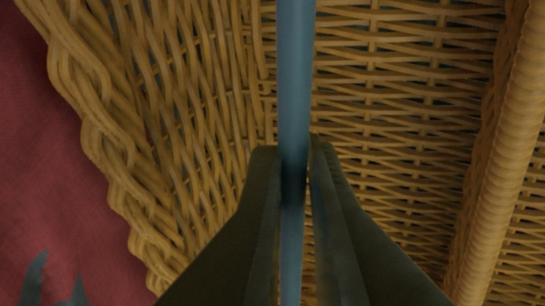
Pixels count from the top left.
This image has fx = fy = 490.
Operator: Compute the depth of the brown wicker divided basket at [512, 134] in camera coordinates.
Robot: The brown wicker divided basket at [512, 134] lies at roughly 100 millimeters from the camera.
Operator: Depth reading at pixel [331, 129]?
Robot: In camera coordinates, pixel [331, 129] has a depth of 179 millimeters.
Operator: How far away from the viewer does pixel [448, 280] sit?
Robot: Pixel [448, 280] is at a depth of 193 millimeters.
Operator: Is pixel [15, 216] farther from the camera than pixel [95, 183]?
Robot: no
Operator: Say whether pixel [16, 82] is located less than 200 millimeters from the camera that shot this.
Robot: yes
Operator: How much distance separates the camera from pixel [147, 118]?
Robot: Pixel [147, 118] has a depth from the camera of 151 millimeters.
